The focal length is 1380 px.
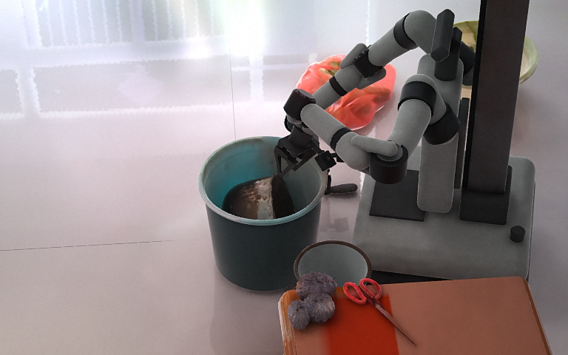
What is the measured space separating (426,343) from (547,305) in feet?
2.597

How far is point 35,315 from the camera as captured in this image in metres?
3.760

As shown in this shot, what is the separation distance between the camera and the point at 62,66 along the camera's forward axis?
180.48 inches

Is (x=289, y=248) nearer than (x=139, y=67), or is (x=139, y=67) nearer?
(x=289, y=248)

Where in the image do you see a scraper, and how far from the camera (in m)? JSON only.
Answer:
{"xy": [338, 189], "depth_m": 4.093}

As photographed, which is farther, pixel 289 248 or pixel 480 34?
pixel 289 248

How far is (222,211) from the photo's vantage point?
3.601 meters

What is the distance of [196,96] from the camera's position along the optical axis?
14.618 ft

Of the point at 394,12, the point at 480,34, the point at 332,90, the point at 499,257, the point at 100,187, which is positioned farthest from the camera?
the point at 394,12

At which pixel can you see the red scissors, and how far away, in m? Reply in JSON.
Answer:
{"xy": [376, 297], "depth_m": 3.174}

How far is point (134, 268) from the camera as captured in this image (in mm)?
3888

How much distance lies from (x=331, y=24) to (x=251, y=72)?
37.8cm

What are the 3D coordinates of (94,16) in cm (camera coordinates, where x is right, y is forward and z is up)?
(-65.9, 479.1, 55.9)

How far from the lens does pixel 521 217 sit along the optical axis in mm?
3731

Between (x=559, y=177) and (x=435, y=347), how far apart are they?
1.239 meters

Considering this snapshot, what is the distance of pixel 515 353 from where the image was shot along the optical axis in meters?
3.057

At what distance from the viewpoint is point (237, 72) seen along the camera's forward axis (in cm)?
454.8

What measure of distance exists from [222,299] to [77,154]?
77.2 centimetres

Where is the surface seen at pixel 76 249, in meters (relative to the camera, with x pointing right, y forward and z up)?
(-0.594, 3.946, -0.206)
